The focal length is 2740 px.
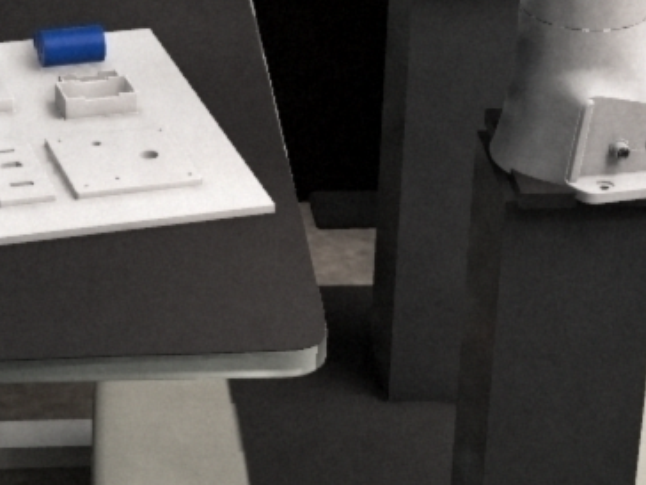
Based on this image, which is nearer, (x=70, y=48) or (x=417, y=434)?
(x=70, y=48)

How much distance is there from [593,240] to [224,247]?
1.108ft

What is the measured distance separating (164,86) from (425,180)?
1.538 ft

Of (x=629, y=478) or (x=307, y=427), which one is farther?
(x=307, y=427)

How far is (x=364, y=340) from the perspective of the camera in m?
3.111

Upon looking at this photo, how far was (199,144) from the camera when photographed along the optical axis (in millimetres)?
2373

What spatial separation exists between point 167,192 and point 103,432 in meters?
0.676

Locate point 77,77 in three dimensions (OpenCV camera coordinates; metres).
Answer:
(-0.222, -0.149, 2.468)

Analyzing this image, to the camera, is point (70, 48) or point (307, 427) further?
point (307, 427)

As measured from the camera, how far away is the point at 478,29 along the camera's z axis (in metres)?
2.795

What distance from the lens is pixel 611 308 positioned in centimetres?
238.3

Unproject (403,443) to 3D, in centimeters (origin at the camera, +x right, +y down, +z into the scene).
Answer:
(8.6, 21.4, 291.7)

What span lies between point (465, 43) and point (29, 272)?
77.1 cm

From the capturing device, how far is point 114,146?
2345mm

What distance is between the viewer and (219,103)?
2467mm

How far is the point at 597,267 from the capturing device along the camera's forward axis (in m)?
2.362

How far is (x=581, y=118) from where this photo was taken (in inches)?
90.18
